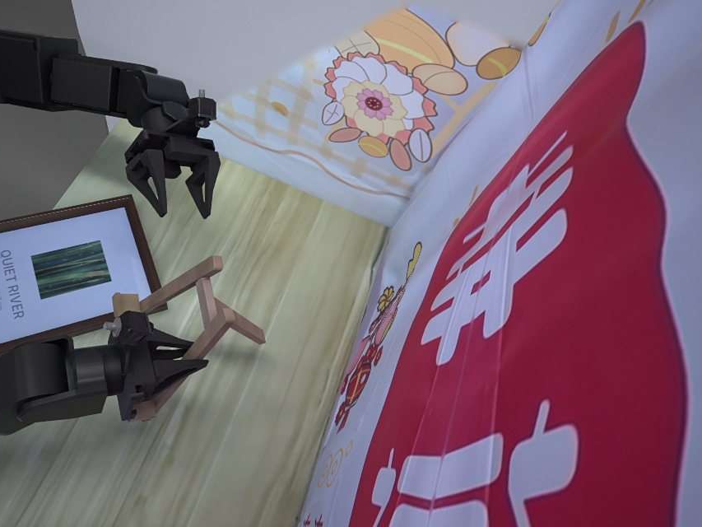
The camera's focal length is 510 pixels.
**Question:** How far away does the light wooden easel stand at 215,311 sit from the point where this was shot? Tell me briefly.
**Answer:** It's 23.2 inches away.

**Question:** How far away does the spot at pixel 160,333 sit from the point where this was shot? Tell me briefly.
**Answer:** It's 22.9 inches away.

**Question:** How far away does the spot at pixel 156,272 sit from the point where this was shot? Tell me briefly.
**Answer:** It's 34.3 inches away.

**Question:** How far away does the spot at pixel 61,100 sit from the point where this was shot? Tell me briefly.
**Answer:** It's 28.7 inches away.

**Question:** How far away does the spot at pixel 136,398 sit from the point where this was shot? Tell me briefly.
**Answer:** It's 20.7 inches away.

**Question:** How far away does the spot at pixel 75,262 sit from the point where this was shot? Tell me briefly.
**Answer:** It's 33.4 inches away.

